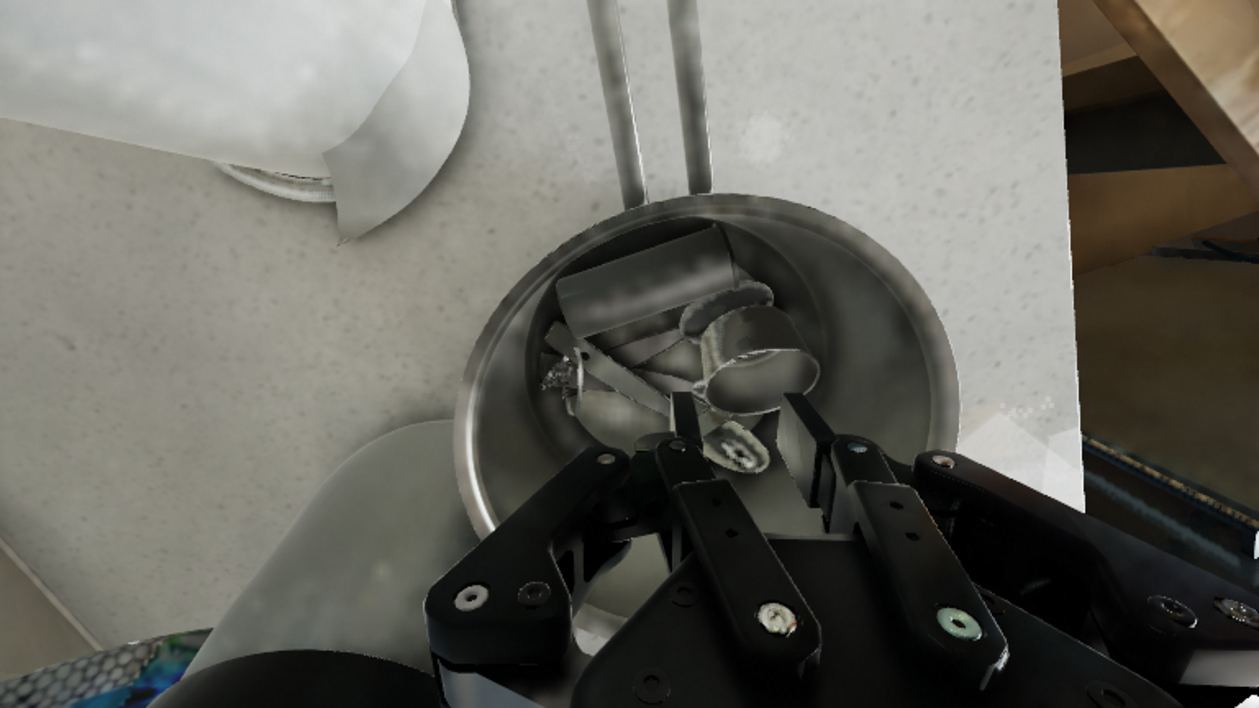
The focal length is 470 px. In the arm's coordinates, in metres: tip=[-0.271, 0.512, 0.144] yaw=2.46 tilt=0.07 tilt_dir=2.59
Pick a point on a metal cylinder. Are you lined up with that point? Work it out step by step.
Metal cylinder: pixel (682, 282)
Going straight down, the gripper lands at: (691, 345)
Error right in the image ≈ -0.010 m
Error up in the image ≈ 0.039 m
Image right, in the arm's axes = (cos(yaw), sin(yaw)) = (cos(2.46), sin(2.46)) = (-0.777, 0.630)
Image up, in the arm's axes = (-sin(yaw), cos(yaw)) = (-0.630, -0.777)
Move = error right × image right + error up × image up = -0.010 × (-0.777, 0.630) + 0.039 × (-0.630, -0.777) = (-0.017, -0.037) m
Goal = tip + move = (-0.271, 0.512) + (-0.017, -0.037) = (-0.288, 0.475) m
Distance to move = √((-0.017)² + (-0.037)²) = 0.041 m
Lined up (within 0.02 m)? 0.041 ≥ 0.02, so no
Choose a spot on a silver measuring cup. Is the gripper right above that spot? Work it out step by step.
Silver measuring cup: pixel (781, 363)
Going straight down, the gripper lands at: (691, 345)
Error right in the image ≈ 0.045 m
Error up in the image ≈ -0.007 m
Image right, in the arm's axes = (cos(yaw), sin(yaw)) = (cos(2.46), sin(2.46)) = (-0.777, 0.630)
Image up, in the arm's axes = (-sin(yaw), cos(yaw)) = (-0.630, -0.777)
Move = error right × image right + error up × image up = 0.045 × (-0.777, 0.630) + (-0.007) × (-0.630, -0.777) = (-0.031, 0.034) m
Goal = tip + move = (-0.271, 0.512) + (-0.031, 0.034) = (-0.302, 0.546) m
Distance to move = √((-0.031)² + 0.034²) = 0.046 m
Lined up (within 0.02 m)? 0.046 ≥ 0.02, so no
